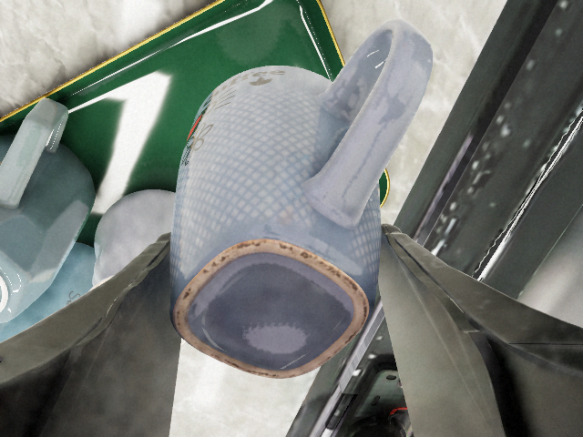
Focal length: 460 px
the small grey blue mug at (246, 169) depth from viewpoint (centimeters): 11.2
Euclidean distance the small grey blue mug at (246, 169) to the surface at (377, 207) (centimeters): 4.1
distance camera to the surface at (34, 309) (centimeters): 28.9
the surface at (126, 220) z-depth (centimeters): 31.4
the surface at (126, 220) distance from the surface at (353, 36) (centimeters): 19.8
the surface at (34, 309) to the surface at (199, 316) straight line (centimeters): 22.9
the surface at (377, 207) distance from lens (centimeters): 13.0
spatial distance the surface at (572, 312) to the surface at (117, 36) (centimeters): 48.3
